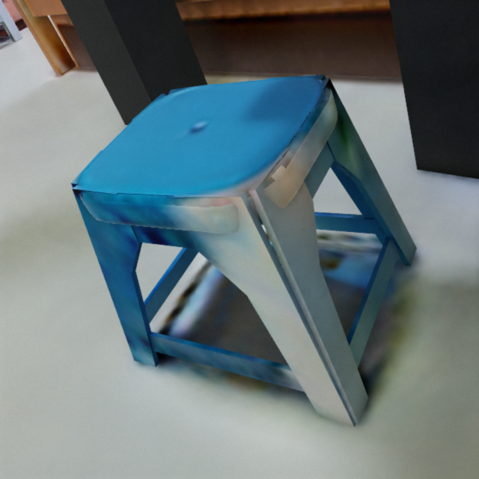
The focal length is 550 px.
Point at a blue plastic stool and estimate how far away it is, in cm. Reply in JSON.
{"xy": [156, 174], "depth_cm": 46.8}
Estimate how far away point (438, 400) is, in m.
0.48
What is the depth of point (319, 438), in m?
0.49
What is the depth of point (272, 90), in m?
0.52
